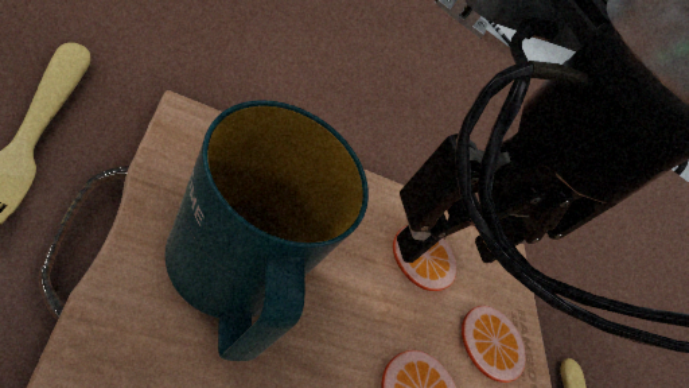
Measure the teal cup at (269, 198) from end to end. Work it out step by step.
True size ≈ 12.0 cm
Opposite edges: (199, 310), (320, 118)
Apparent size = √((320 − 199)² + (310 − 118)²) = 227 px
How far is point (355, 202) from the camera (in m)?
0.240
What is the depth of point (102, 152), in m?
0.313
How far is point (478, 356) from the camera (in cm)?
33.6
